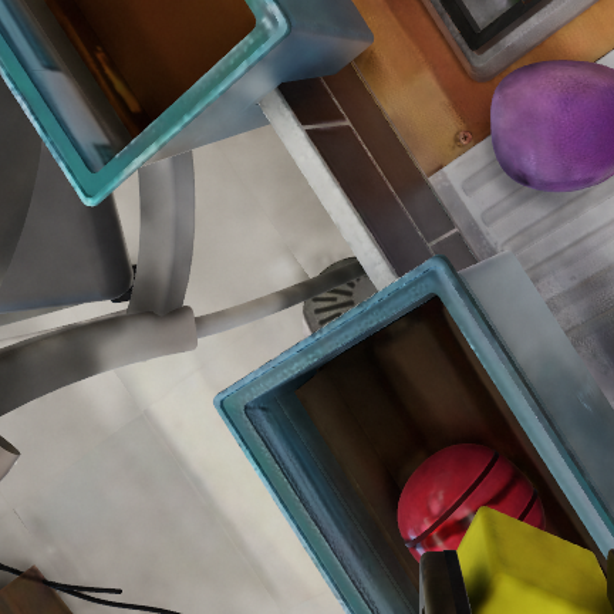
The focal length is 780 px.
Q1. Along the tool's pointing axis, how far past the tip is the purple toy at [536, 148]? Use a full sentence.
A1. The axial distance from the jaws to the purple toy at [536, 148] is 0.171 m.

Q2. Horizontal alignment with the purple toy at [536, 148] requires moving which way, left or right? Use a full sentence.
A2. Measured against the claw, the purple toy at [536, 148] lies right.

